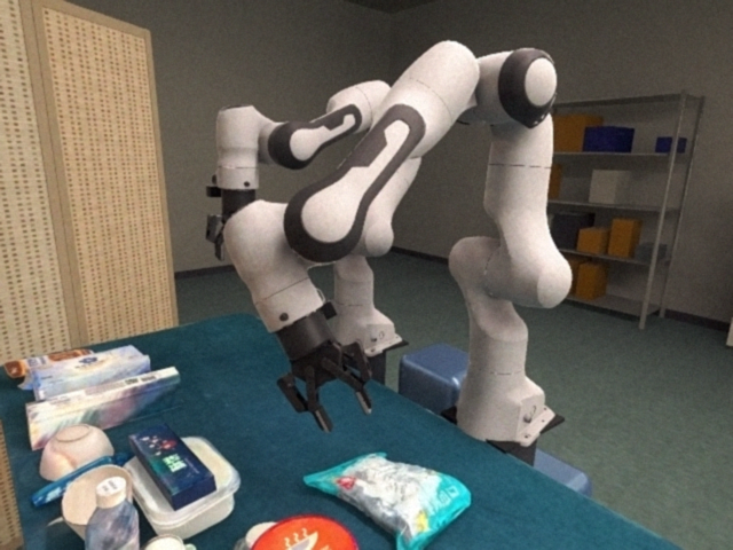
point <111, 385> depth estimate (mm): 945
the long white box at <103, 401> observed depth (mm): 911
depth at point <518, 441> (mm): 904
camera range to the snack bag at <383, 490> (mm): 722
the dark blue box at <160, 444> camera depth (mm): 708
